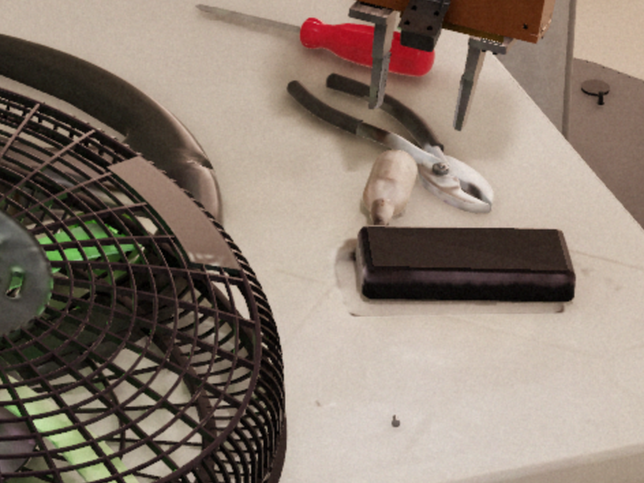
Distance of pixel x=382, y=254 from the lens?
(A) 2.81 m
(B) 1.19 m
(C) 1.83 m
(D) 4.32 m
(A) 2.81 m
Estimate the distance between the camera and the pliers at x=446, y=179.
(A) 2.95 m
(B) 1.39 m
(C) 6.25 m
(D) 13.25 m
(A) 2.95 m
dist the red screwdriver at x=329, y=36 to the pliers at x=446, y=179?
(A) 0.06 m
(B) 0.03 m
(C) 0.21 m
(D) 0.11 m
(C) 0.21 m
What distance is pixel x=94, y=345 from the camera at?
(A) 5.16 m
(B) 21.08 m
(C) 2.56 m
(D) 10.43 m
(C) 2.56 m
